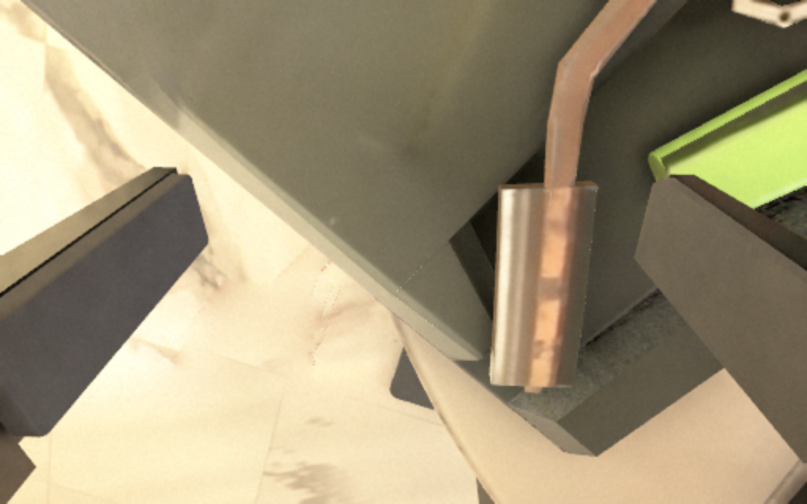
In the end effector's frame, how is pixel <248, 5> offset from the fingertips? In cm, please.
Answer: left by 5 cm / up by 3 cm / forward by 7 cm
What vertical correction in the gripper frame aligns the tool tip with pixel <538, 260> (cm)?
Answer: down by 3 cm
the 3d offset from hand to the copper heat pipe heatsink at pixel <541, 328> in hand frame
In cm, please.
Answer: right by 4 cm / down by 6 cm / forward by 3 cm
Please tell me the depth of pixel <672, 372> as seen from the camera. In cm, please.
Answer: 15 cm
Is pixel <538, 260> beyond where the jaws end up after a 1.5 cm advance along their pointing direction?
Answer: yep
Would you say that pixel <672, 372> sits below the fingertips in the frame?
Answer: yep
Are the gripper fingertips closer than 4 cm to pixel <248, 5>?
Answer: nope
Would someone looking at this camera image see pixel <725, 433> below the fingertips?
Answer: yep
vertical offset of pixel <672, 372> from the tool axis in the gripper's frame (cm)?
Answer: down by 8 cm
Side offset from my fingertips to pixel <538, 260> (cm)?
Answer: right by 4 cm
